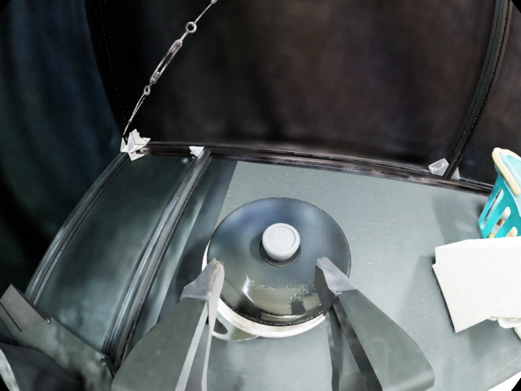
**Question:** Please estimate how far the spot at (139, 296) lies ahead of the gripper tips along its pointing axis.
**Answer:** 1.0 centimeters

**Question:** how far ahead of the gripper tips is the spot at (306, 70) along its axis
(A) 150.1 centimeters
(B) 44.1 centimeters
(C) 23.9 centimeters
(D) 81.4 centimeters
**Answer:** C

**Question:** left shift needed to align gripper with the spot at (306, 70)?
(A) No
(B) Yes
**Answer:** A

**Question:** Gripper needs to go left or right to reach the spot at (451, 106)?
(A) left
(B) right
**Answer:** B

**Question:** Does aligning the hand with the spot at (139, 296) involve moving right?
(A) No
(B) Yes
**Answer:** A

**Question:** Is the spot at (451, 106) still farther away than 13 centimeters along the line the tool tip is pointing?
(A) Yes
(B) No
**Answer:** A

